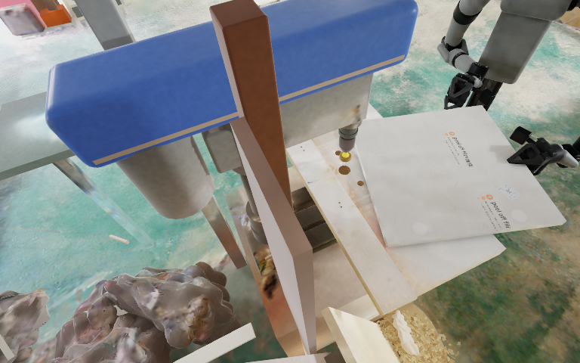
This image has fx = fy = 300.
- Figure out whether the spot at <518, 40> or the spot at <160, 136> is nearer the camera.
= spot at <160, 136>
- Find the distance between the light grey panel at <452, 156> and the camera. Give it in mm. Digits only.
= 899
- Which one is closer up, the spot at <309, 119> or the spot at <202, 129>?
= spot at <202, 129>
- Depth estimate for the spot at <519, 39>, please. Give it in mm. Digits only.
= 1163
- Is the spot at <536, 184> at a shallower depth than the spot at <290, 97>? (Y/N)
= N
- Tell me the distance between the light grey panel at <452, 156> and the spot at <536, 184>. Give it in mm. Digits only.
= 216
